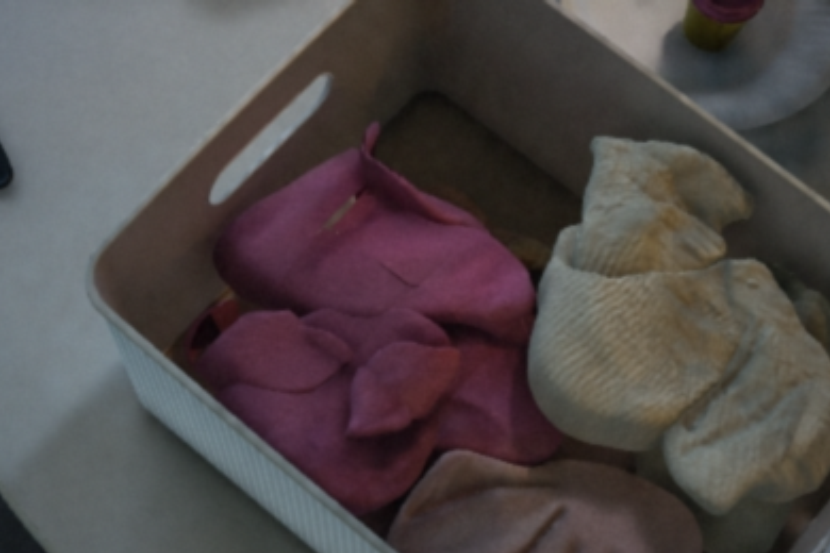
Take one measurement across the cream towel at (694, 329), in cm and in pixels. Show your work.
Real span ≈ 13.6 cm
Edge pixels: (596, 444), (756, 257)
Span in the image = √((756 − 596)² + (444 − 257)²) = 246 px
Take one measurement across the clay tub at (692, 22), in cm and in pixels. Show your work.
Real span ≈ 3.5 cm
Edge pixels: (683, 21), (735, 38)
Span in the image = √((735 − 683)² + (38 − 21)²) = 55 px
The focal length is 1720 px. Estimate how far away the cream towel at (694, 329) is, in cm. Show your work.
Distance = focal length × real span ÷ span in the image = 1720 × 13.6 ÷ 246 = 95.1 cm
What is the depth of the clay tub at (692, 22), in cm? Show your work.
Distance = focal length × real span ÷ span in the image = 1720 × 3.5 ÷ 55 = 109.5 cm
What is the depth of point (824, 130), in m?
1.098
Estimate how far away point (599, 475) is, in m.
0.933
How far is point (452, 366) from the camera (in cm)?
88.8
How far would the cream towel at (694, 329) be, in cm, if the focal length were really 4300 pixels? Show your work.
Distance = focal length × real span ÷ span in the image = 4300 × 13.6 ÷ 246 = 237.7 cm
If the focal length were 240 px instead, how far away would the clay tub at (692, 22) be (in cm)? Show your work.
Distance = focal length × real span ÷ span in the image = 240 × 3.5 ÷ 55 = 15.3 cm
